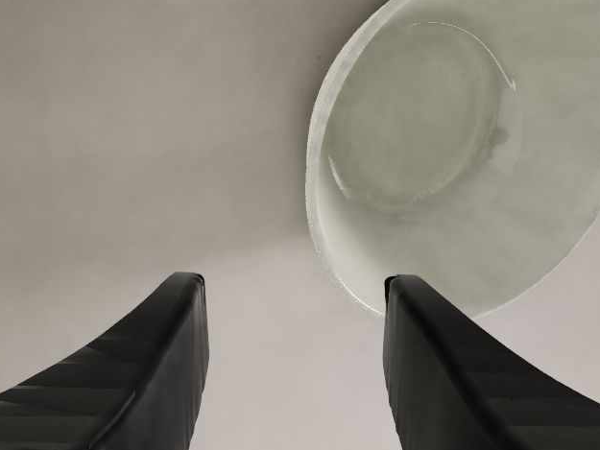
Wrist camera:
Q: Please verify whether the lens is less than 20cm from point (228, 377).
a. Yes b. No
A: b. No
Q: From this vantage point, how far off is point (36, 376)?
a. 4.5cm b. 7.4cm
A: b. 7.4cm
Q: distance camera point (254, 264)
a. 24.7cm b. 14.2cm
A: a. 24.7cm
Q: What's the depth of point (160, 84) in this frame?
a. 40.6cm b. 20.3cm c. 5.1cm d. 10.1cm
A: b. 20.3cm
Q: Estimate depth: point (179, 397).
a. 4.8cm b. 18.9cm c. 9.6cm
A: c. 9.6cm
Q: Is it more than 40cm from the camera to point (504, 65)?
a. Yes b. No
A: b. No
